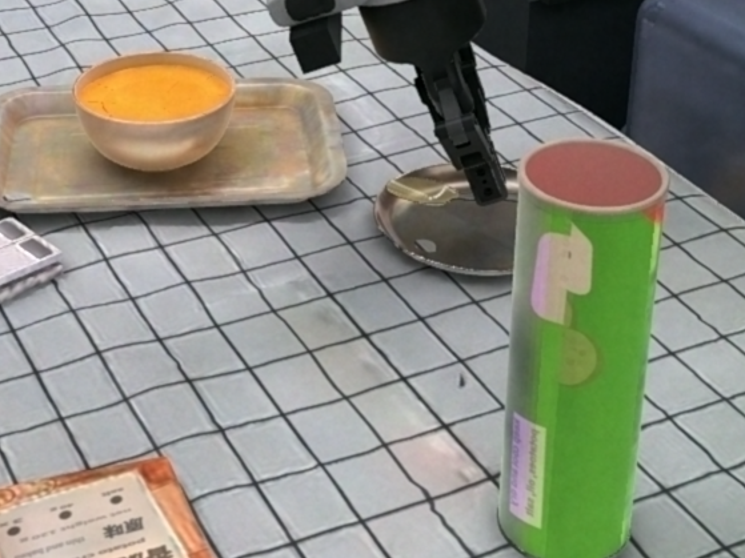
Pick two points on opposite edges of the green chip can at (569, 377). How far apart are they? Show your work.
True size ≈ 6.4 cm
Edges: (507, 371), (644, 385)
Apparent size = sqrt((644 - 507)^2 + (385 - 371)^2) = 138 px
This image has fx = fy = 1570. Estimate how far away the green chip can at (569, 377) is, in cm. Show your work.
Distance from the camera = focal length * true size / apparent size = 1570 * 6.4 / 138 = 72.8 cm
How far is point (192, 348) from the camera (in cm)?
93.6
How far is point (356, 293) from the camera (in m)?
0.986
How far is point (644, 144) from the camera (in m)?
1.382
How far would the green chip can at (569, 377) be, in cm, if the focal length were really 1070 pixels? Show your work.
Distance from the camera = focal length * true size / apparent size = 1070 * 6.4 / 138 = 49.6 cm
